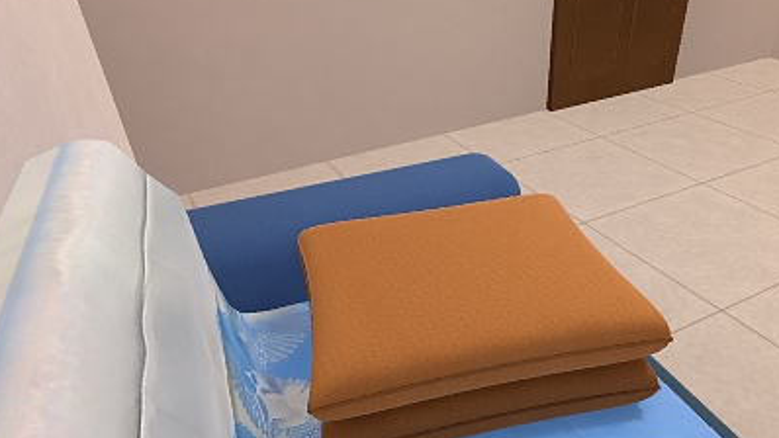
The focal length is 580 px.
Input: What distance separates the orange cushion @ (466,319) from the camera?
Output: About 781 mm
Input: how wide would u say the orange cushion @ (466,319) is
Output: About 451 mm
